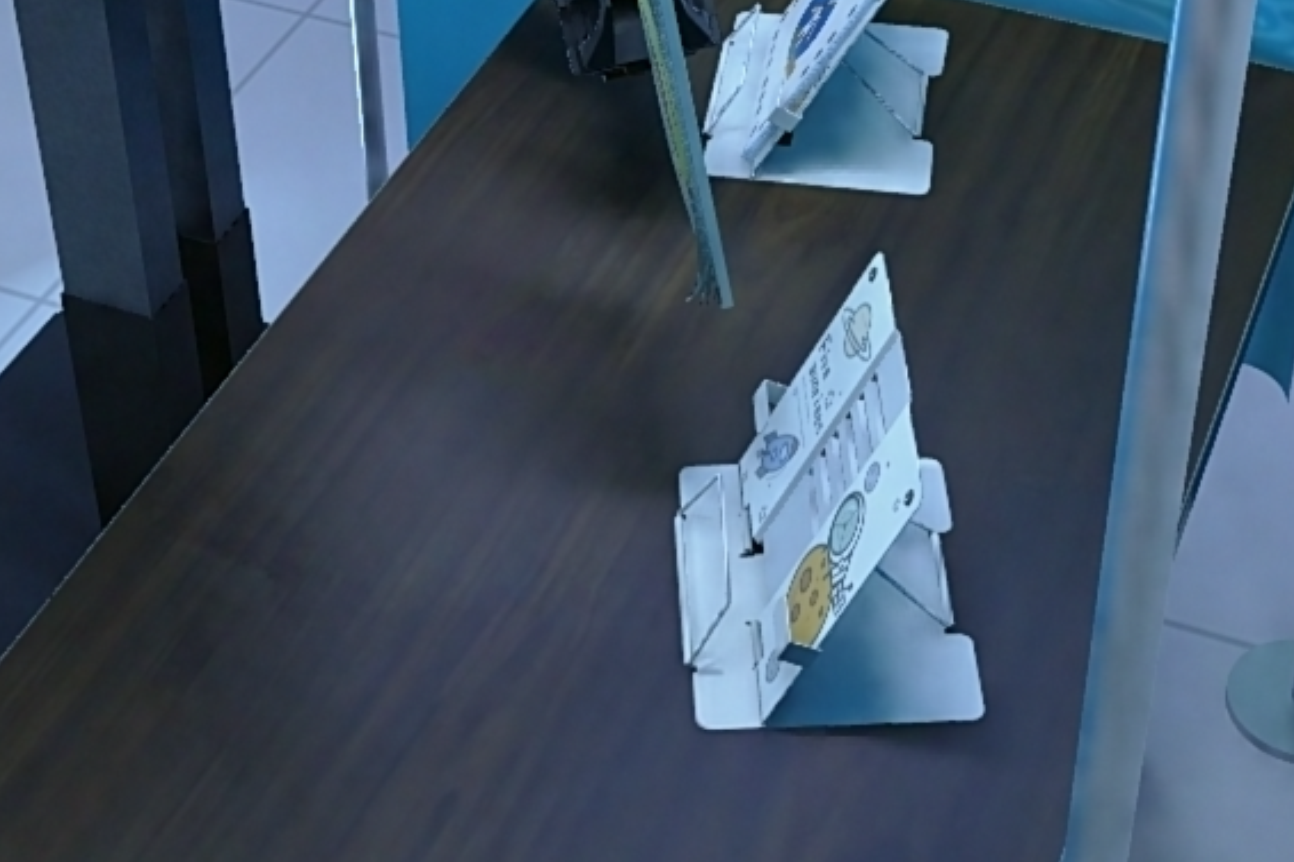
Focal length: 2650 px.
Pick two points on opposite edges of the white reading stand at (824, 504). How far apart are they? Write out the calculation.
Physical size ≈ 17.0 cm
Endpoints: (674, 531), (943, 484)
Apparent size = √((943 − 674)² + (531 − 484)²) = 273 px
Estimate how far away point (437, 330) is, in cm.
174.8
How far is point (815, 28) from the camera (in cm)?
189.2
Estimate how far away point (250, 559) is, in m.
1.578
